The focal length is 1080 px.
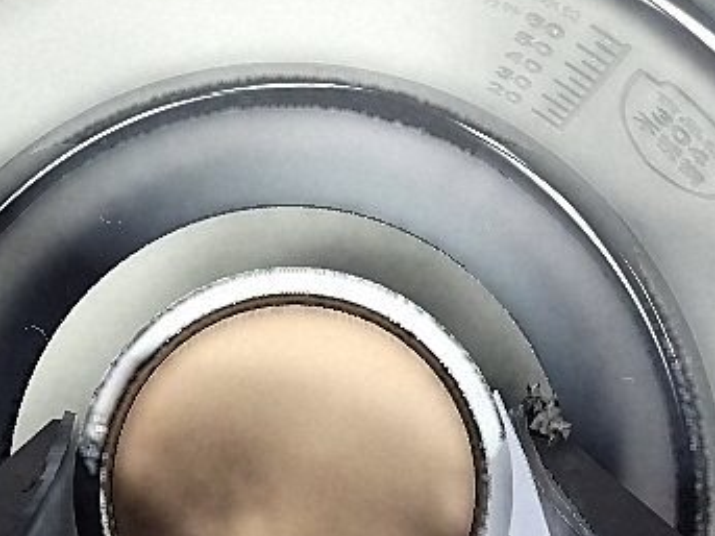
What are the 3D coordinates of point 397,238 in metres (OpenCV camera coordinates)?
(0.005, -0.003, 0.138)

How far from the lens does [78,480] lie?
104 mm

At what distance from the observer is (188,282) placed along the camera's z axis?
133mm

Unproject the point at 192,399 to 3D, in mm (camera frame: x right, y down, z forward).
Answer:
(-16, 13, 104)

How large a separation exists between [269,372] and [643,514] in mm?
37

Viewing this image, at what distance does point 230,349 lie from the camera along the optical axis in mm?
106

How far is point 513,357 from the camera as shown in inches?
5.34

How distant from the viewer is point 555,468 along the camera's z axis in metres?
0.104

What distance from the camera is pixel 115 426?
0.105 metres

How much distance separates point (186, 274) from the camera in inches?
5.26

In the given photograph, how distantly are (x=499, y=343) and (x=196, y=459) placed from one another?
0.048 m

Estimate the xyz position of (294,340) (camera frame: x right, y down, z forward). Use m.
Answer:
(-0.006, 0.007, 0.107)

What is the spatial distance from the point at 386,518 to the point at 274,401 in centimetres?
1.6

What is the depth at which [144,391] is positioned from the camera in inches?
4.17

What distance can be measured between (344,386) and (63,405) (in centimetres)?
4.3

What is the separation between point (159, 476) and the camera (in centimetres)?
10.3
